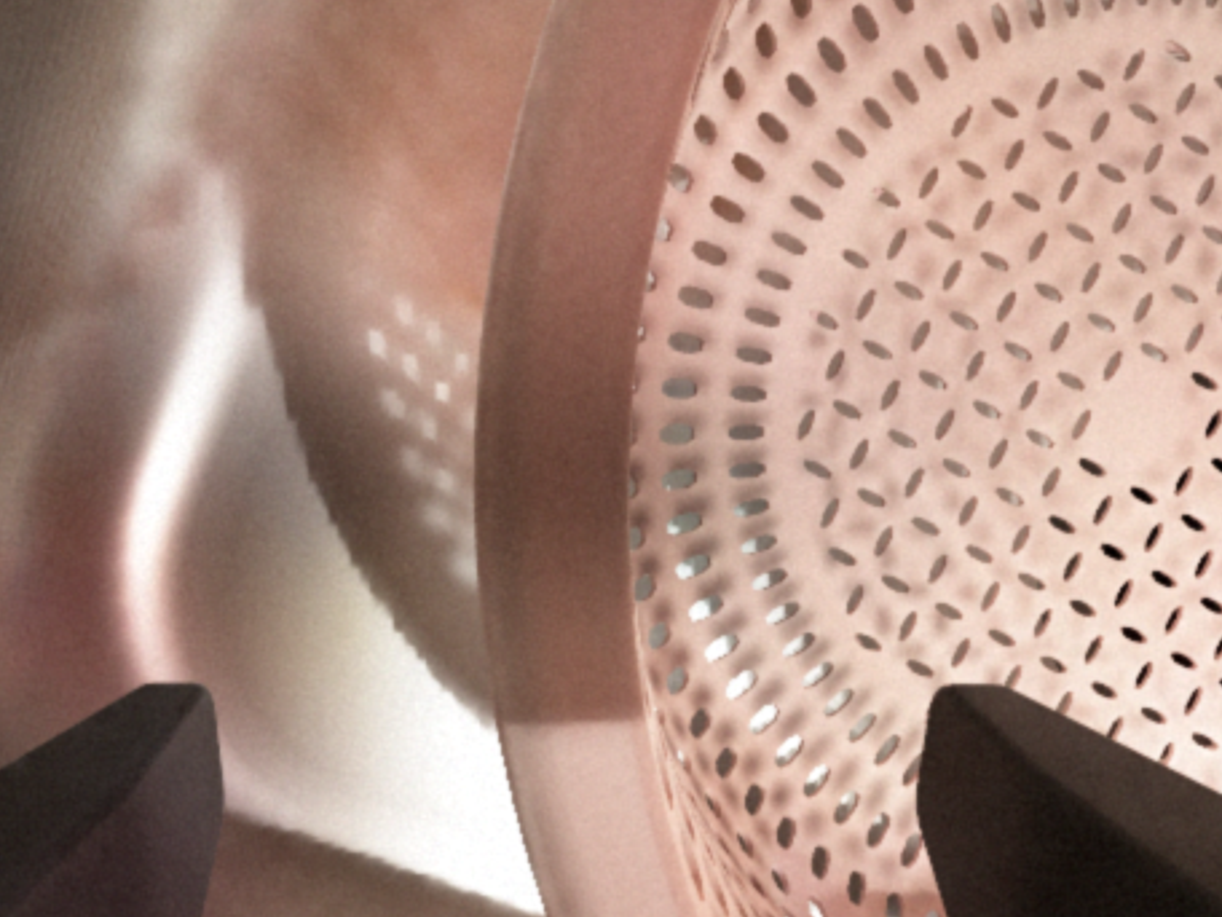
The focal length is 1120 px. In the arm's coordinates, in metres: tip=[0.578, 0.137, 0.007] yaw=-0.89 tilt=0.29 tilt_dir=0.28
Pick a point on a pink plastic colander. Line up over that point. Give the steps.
Pink plastic colander: at (641, 17)
Where the gripper would land: (515, 644)
Gap right in the image ≈ 0.011 m
Gap up in the image ≈ 0.057 m
Image right, in the arm's axes = (cos(yaw), sin(yaw)) = (cos(-0.89), sin(-0.89)) = (0.629, -0.777)
Image up, in the arm's axes = (-sin(yaw), cos(yaw)) = (0.777, 0.629)
Move = gap right × image right + gap up × image up = 0.011 × (0.629, -0.777) + 0.057 × (0.777, 0.629) = (0.051, 0.027) m
Goal = tip + move = (0.578, 0.137) + (0.051, 0.027) = (0.629, 0.164) m
Length of the move = √(0.051² + 0.027²) = 0.058 m
Lined up to begin with (within 0.02 m)? 0.058 ≥ 0.02, so no
